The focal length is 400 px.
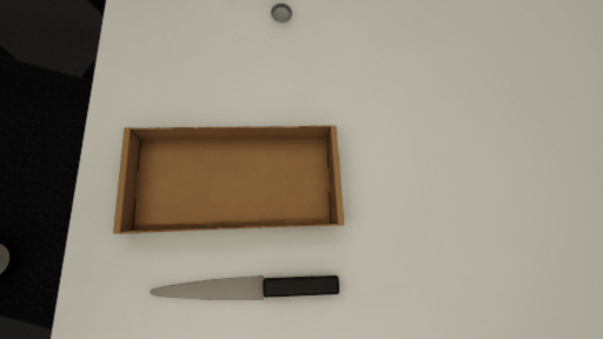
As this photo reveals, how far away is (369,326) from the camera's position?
1.536 feet

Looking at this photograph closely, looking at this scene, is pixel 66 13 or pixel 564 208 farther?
pixel 66 13

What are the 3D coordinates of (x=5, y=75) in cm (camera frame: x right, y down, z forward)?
(-58.6, -18.5, 78.8)

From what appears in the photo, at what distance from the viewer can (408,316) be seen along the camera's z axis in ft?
1.556

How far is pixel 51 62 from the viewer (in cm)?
131.8

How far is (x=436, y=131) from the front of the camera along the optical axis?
0.538m

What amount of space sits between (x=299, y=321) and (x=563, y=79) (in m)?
0.499

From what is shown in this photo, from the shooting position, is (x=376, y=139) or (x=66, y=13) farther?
(x=66, y=13)

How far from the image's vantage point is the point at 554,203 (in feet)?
1.715

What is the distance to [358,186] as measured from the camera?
0.511m

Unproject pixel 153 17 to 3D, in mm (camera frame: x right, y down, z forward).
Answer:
(-205, -212, 553)

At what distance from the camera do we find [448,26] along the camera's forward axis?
0.581 meters

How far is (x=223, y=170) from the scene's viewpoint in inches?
19.68

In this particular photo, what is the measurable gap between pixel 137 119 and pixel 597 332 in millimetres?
630

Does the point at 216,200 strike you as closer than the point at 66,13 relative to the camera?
Yes

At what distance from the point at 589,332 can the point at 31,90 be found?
996mm

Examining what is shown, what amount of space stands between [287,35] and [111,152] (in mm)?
282

